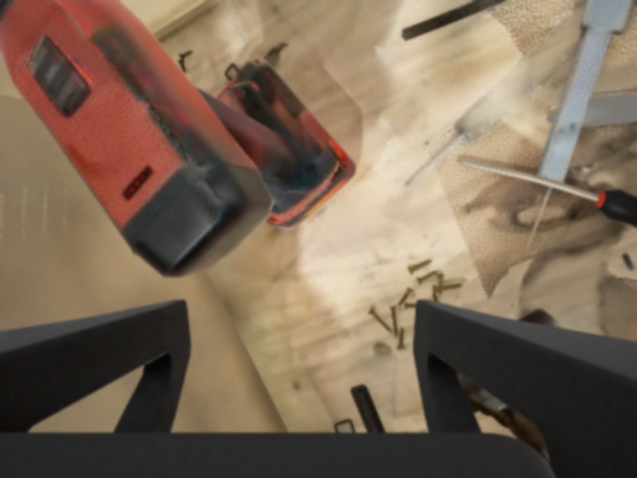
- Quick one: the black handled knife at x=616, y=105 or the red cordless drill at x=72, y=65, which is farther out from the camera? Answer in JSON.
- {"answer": "black handled knife"}
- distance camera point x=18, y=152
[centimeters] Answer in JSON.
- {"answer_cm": 29.9}
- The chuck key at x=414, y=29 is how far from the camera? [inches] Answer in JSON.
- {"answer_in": 13.7}
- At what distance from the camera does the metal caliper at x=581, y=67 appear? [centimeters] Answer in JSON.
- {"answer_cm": 31.7}
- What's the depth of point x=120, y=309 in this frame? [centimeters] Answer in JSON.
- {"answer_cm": 30.7}
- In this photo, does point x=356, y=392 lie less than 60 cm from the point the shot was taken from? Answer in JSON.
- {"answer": true}
